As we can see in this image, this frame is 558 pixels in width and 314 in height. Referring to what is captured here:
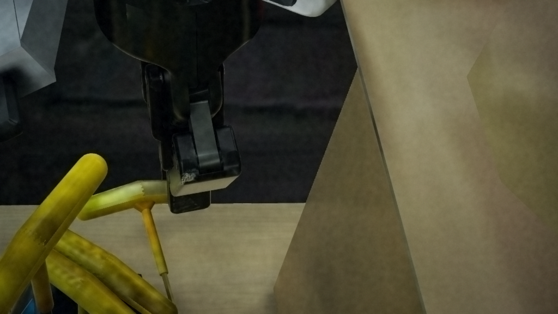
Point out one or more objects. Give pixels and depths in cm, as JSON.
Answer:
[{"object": "hex key", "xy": [111, 204], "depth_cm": 60.7}]

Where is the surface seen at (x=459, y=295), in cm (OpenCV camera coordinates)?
(4.2, 3.2, 27.8)

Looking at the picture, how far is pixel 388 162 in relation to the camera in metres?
0.296

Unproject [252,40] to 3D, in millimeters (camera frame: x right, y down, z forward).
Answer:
(-42, -184, 1873)

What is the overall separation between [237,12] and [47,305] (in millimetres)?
151

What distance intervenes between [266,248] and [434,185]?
37.8 cm

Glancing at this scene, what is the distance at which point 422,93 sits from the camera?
31.3 cm

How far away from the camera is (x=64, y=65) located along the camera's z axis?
70.07 inches

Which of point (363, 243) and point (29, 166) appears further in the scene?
point (29, 166)

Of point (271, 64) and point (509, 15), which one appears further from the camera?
point (271, 64)

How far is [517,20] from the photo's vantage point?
1.106 feet

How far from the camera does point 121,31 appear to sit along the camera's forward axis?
0.501 m

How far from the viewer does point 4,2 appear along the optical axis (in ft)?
1.453

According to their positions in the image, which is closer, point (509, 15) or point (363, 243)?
point (509, 15)

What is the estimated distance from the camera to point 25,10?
439mm

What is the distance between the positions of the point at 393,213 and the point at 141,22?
135 mm

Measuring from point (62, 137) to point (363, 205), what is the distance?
1.278 meters

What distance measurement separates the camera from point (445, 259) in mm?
283
